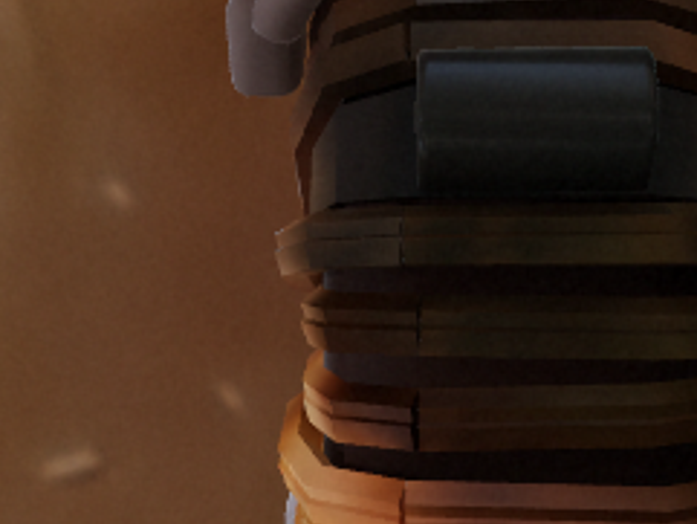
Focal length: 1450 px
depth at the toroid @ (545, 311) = 5.0 inches
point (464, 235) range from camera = 5.0 inches
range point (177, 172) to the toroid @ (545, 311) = 5.0 inches
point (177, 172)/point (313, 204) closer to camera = Point (313, 204)
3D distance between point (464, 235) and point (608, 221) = 0.5 inches
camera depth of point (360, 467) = 5.3 inches
